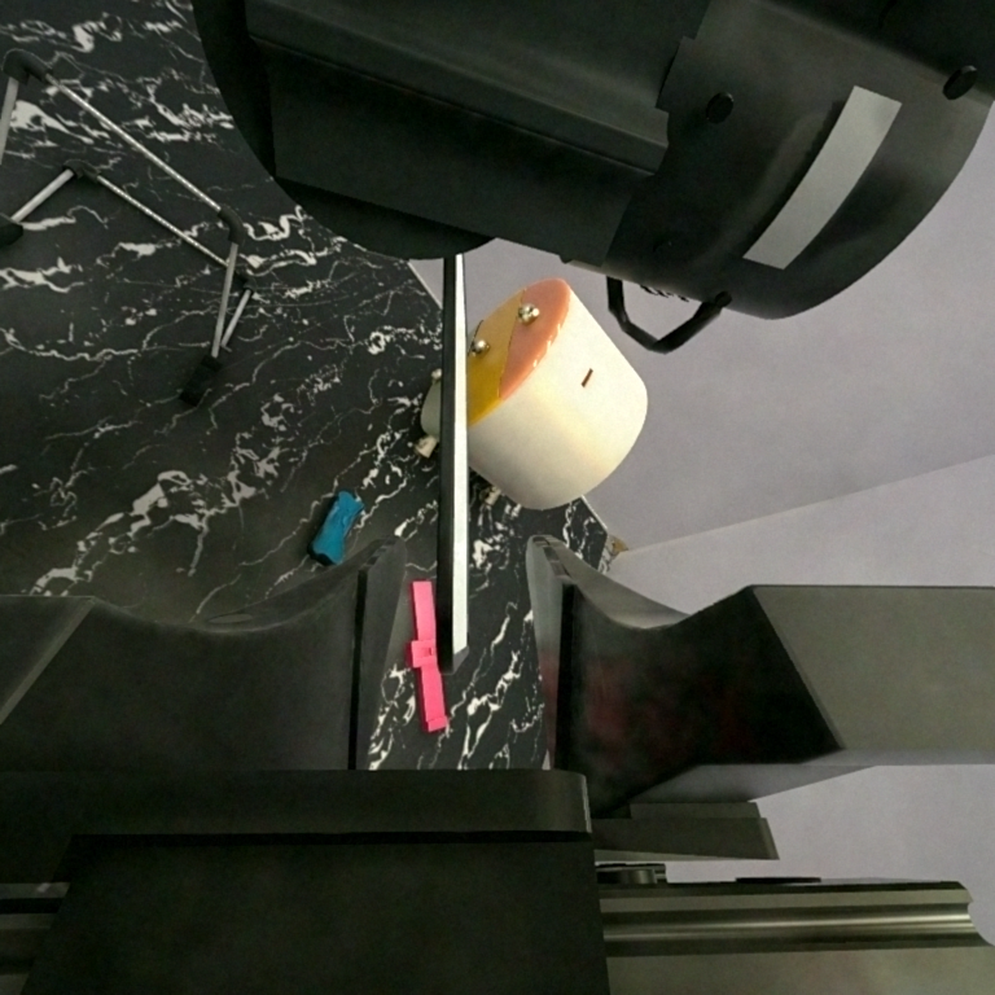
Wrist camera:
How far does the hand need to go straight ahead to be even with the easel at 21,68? In the gripper's forward direction, the gap from the tips to the easel measures 12.3 inches.
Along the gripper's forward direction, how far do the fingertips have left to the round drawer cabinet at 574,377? Counting only the direction the gripper points, the round drawer cabinet is ahead of the jaw tips by 12.1 inches.
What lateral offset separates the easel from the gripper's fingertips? The lateral offset of the easel from the gripper fingertips is 11.5 inches to the left.
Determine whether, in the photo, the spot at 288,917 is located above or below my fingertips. In the photo, the spot at 288,917 is below the fingertips.
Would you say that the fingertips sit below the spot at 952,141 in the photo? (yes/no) Yes.
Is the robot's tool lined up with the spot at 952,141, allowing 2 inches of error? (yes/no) No.
